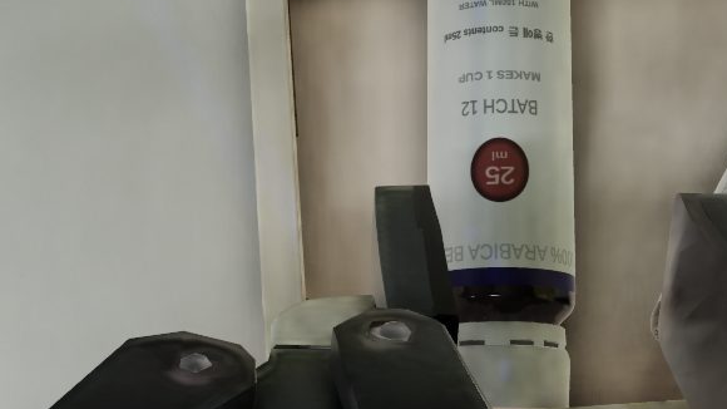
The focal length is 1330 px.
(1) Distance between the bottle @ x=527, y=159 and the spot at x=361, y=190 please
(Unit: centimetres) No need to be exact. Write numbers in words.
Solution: Three centimetres
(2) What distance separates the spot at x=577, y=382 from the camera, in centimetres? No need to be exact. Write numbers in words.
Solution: Twenty-three centimetres
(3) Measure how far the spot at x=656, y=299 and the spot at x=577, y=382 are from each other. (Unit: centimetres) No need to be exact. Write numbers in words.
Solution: Two centimetres
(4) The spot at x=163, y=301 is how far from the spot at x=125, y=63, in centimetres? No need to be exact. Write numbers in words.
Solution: Four centimetres
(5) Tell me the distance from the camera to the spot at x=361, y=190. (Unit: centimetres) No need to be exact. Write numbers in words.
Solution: Twenty-three centimetres
